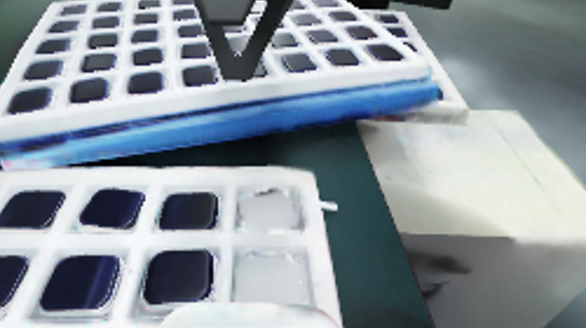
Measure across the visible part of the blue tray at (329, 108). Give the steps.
Actual size ≈ 46.8 cm
Edge pixels: (0, 159), (440, 93)
Apparent size = sqrt((440 - 0)^2 + (159 - 93)^2) = 445 px
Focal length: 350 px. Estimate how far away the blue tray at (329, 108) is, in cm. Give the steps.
Depth = focal length * actual size / apparent size = 350 * 46.8 / 445 = 36.8 cm
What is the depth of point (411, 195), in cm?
68.2
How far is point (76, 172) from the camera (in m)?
0.296
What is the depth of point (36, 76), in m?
0.382
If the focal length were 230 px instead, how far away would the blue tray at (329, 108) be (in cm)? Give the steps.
Depth = focal length * actual size / apparent size = 230 * 46.8 / 445 = 24.2 cm
